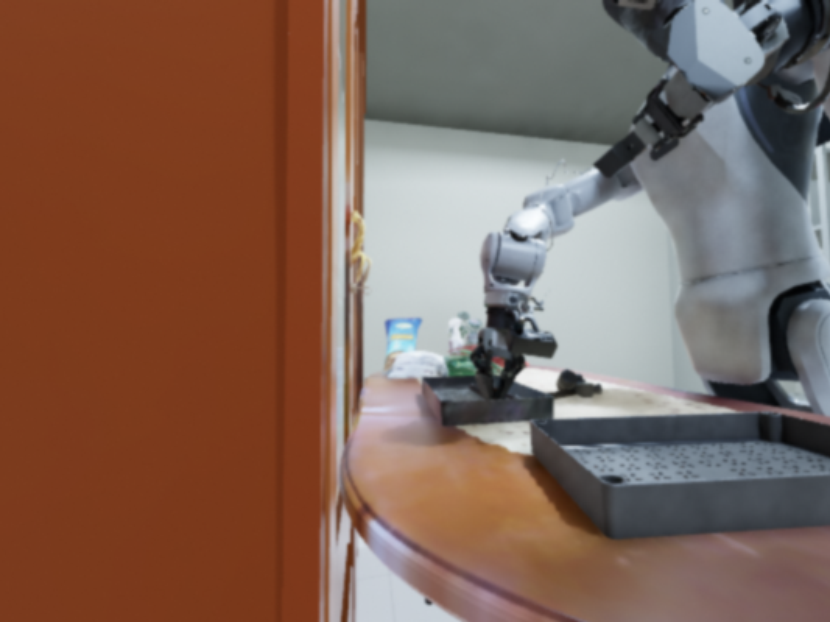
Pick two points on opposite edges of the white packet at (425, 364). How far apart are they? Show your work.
Actual span ≈ 15.4 cm
Edge pixels: (392, 364), (446, 364)
Apparent span = 446 - 392 = 54 px
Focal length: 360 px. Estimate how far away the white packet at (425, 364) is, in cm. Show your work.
Depth = focal length · actual span / apparent span = 360 · 15.4 / 54 = 102.7 cm
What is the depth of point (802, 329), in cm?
59.0
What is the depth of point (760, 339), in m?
0.608
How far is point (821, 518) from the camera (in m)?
0.230
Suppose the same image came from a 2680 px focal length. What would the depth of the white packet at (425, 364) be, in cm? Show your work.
Depth = focal length · actual span / apparent span = 2680 · 15.4 / 54 = 764.3 cm
